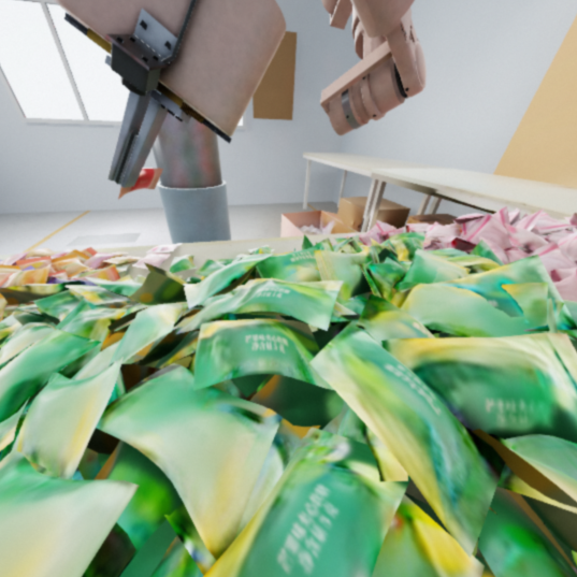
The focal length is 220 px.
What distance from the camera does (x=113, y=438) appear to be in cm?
9.9

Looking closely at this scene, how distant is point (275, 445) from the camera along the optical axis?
3.71 inches

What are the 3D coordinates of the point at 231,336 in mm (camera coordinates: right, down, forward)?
(-30, 25, 108)

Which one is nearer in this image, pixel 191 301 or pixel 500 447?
pixel 500 447

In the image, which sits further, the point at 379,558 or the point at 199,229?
the point at 199,229

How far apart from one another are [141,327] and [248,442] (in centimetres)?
8.9

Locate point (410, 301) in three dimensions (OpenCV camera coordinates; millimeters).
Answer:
(81, 9, 154)

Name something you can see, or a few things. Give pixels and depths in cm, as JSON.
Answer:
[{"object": "pink candy", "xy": [575, 219], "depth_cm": 31.4}, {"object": "pale green candy", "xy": [214, 464], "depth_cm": 7.8}]

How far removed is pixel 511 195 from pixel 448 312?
51.38 inches

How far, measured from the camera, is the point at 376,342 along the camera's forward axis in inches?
4.43

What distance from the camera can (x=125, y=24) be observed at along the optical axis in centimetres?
15.6

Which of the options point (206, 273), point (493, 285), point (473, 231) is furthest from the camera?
point (473, 231)

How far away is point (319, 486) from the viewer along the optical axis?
0.075 m

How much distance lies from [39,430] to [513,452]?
0.562 ft

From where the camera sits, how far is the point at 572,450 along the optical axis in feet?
0.257

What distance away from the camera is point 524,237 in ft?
0.905

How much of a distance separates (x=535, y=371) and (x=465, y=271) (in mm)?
120

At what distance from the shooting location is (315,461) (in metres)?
0.086
